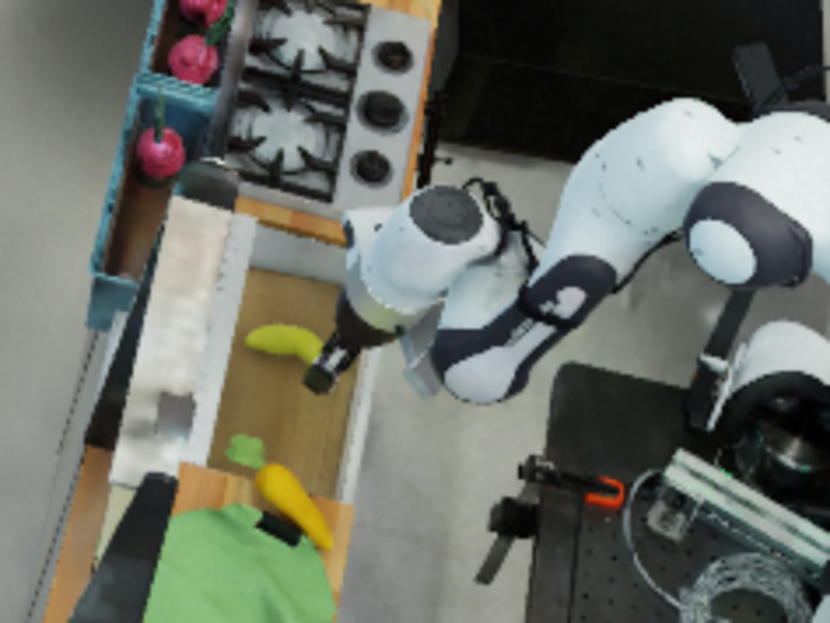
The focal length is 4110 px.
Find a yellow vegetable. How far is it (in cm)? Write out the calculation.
Location: (306, 512)
Edges: (231, 438), (332, 538)
Size in the image = sqrt((332 - 231)**2 + (538 - 438)**2) = 142 px
Real size ~ 15.4 cm
Depth = focal length * real size / size in the image = 4110 * 15.4 / 142 = 445.7 cm
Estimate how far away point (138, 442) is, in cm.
371.5
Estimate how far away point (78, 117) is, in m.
5.219
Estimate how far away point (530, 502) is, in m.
4.178
